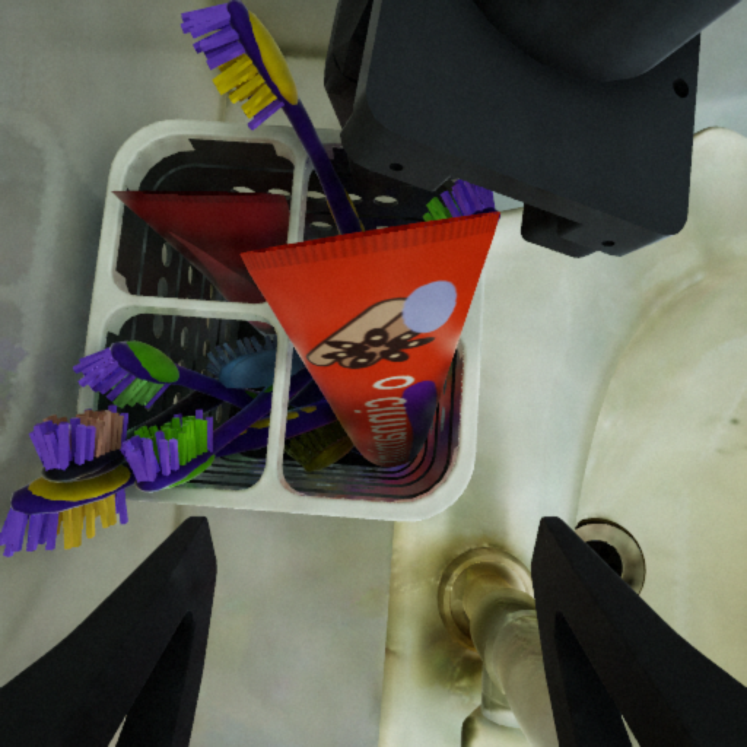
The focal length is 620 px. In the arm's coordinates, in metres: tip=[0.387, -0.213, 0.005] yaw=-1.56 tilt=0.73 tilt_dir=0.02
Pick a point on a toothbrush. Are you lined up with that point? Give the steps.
Toothbrush: at (276, 88)
Going straight down, the gripper lands at: (376, 507)
Error right in the image ≈ -0.025 m
Error up in the image ≈ 0.107 m
Image right, in the arm's axes = (cos(yaw), sin(yaw)) = (cos(-1.56), sin(-1.56)) = (0.011, -1.000)
Image up, in the arm's axes = (-sin(yaw), cos(yaw)) = (1.000, 0.011)
Move = error right × image right + error up × image up = -0.025 × (0.011, -1.000) + 0.107 × (1.000, 0.011) = (0.107, 0.026) m
Target = tip + move = (0.387, -0.213) + (0.107, 0.026) = (0.494, -0.187) m
Distance to move = √(0.107² + 0.026²) = 0.110 m
Lined up (within 0.02 m)? 0.110 ≥ 0.02, so no
